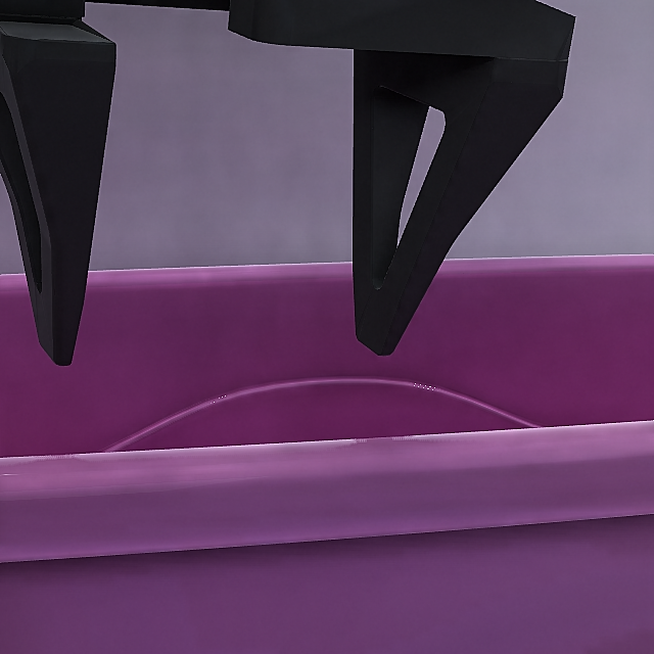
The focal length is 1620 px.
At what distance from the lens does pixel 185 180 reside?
1.905ft

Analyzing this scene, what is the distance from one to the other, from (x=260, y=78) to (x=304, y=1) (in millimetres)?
276

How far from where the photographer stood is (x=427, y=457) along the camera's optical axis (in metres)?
0.30

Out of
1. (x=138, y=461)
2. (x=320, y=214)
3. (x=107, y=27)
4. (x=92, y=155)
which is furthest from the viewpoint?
(x=320, y=214)

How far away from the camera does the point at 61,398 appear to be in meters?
0.52

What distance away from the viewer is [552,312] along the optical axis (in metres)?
0.57

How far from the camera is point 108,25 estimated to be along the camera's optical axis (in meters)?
0.56

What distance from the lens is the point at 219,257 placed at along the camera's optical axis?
0.59 metres

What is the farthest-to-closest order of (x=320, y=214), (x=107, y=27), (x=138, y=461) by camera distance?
(x=320, y=214)
(x=107, y=27)
(x=138, y=461)

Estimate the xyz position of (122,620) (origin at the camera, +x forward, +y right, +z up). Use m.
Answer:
(0.302, -0.038, -0.055)

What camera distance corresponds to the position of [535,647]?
33.1 centimetres

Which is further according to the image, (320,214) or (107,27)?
(320,214)

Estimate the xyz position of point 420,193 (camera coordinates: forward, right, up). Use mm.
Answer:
(357, 21, 29)

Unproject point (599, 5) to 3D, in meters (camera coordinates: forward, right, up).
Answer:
(0.625, 0.105, 0.124)

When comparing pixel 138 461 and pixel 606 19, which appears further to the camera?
pixel 606 19

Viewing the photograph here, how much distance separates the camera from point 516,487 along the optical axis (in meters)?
0.30

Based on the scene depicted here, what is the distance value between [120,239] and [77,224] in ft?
0.85

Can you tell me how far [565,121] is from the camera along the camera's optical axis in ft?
2.06

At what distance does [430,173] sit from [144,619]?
116 mm

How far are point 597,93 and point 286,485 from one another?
1.235 ft

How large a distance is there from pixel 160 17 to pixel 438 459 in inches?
12.20

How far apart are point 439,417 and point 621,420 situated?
0.07 m

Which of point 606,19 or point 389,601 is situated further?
point 606,19
